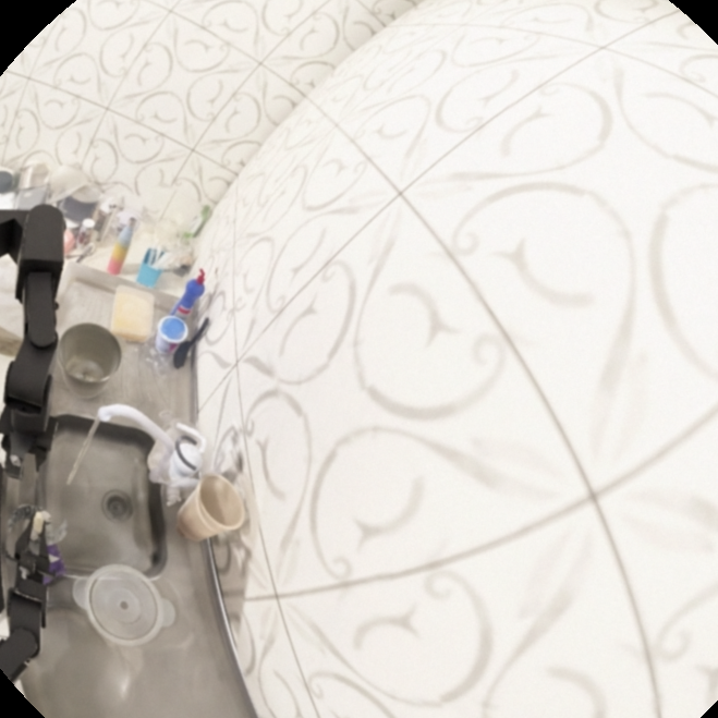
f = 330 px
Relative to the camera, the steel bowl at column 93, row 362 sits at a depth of 29.3 in.
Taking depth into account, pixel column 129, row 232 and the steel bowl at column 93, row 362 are 24.6 in apart.
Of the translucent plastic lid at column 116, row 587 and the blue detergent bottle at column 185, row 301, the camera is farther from the blue detergent bottle.
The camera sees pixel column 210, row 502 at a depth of 22.6 in.
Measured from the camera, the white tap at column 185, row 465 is 19.4 in away.
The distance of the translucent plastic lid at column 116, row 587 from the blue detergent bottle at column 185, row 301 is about 34.6 in.
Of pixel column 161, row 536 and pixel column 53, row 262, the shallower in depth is pixel column 53, row 262.
